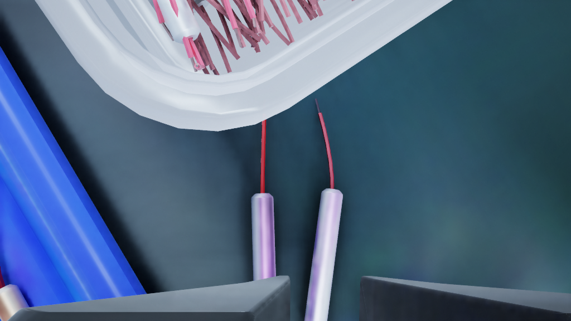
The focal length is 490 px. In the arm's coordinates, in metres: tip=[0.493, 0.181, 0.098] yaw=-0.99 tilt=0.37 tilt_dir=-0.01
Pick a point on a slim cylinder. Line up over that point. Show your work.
Slim cylinder: pixel (322, 279)
Going straight down, the gripper lands at: (298, 289)
Error right in the image ≈ 0.005 m
Error up in the image ≈ 0.004 m
Image right, in the arm's axes = (cos(yaw), sin(yaw)) = (cos(-0.99), sin(-0.99)) = (0.549, -0.836)
Image up, in the arm's axes = (-sin(yaw), cos(yaw)) = (0.836, 0.549)
Move = error right × image right + error up × image up = 0.005 × (0.549, -0.836) + 0.004 × (0.836, 0.549) = (0.006, -0.002) m
Target = tip + move = (0.493, 0.181) + (0.006, -0.002) = (0.499, 0.179) m
Length of the move = √(0.006² + (-0.002)²) = 0.006 m
Already lined up (within 0.02 m)? 0.006 < 0.02, so yes
